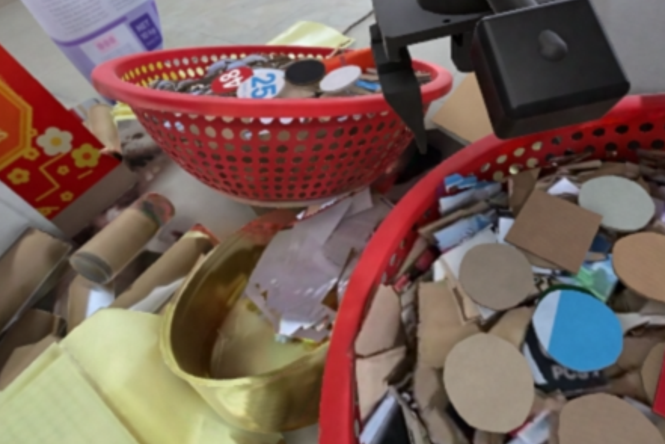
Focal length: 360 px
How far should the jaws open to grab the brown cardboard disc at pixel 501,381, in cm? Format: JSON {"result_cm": 5.9}
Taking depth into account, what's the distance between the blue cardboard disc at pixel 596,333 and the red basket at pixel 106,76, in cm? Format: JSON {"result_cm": 49.3}
